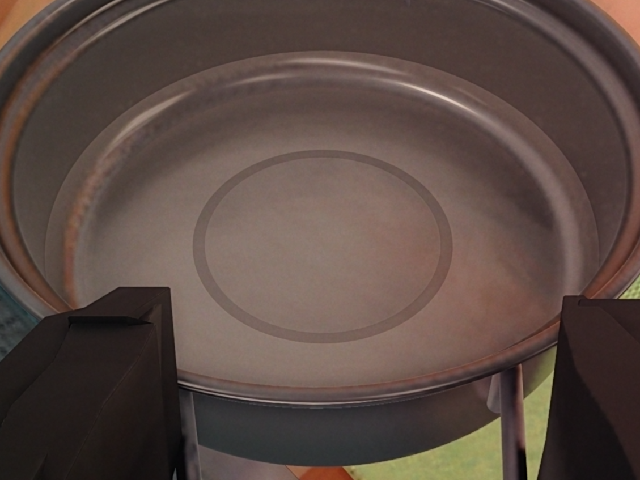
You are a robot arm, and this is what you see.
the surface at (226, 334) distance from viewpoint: 5 inches
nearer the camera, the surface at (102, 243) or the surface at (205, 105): the surface at (102, 243)
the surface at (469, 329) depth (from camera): 5 inches
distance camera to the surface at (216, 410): 4 inches
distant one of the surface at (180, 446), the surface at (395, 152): the surface at (395, 152)
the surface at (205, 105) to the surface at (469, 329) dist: 3 inches
